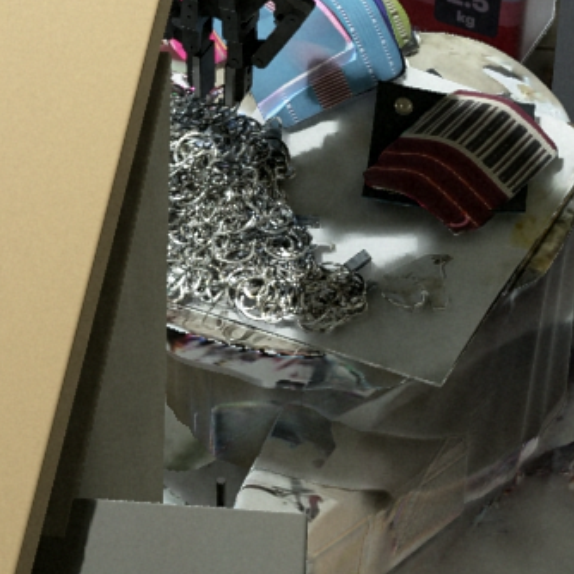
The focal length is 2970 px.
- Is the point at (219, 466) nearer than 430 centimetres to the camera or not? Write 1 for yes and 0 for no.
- 1
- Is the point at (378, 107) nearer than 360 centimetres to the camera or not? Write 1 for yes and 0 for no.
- 1
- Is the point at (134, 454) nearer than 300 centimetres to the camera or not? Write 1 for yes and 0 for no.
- 1
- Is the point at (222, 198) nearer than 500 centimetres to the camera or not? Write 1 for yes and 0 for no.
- 1
